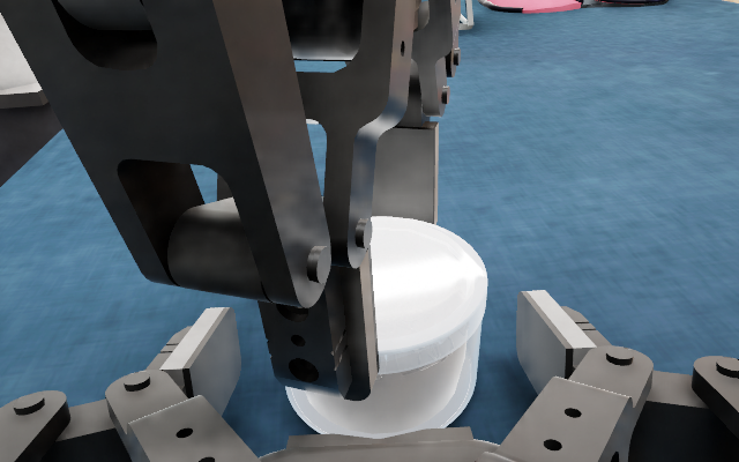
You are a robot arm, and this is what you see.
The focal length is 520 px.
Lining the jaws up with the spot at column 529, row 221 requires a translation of 2.7 inches to the right and 0.5 inches up.
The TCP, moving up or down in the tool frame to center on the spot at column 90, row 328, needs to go 0.6 inches down.
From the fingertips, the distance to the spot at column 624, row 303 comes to 3.5 inches.
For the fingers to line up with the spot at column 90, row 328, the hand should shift 4.0 inches to the left.
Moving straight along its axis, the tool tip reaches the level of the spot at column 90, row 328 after 1.0 inches.
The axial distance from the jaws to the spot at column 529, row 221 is 3.1 inches.
